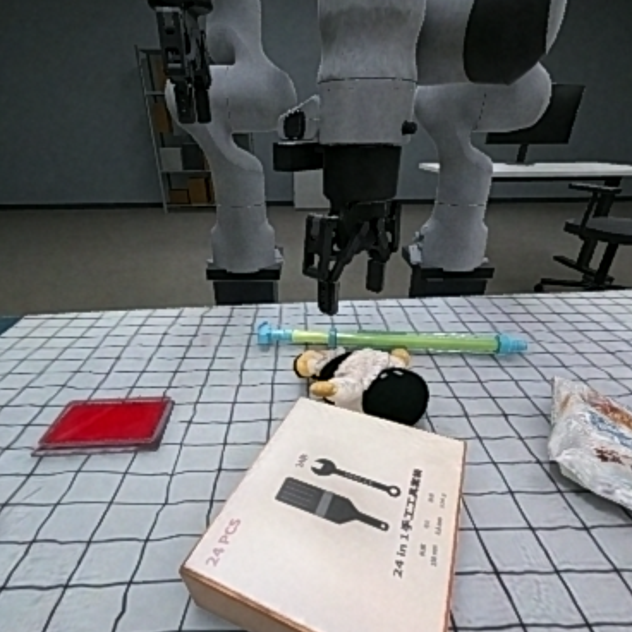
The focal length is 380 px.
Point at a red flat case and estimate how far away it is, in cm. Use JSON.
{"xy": [126, 425], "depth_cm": 43.4}
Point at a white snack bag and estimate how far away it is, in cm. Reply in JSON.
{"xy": [619, 454], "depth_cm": 36.8}
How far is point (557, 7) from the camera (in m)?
0.302
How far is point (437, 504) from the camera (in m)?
0.299
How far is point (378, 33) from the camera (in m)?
0.295
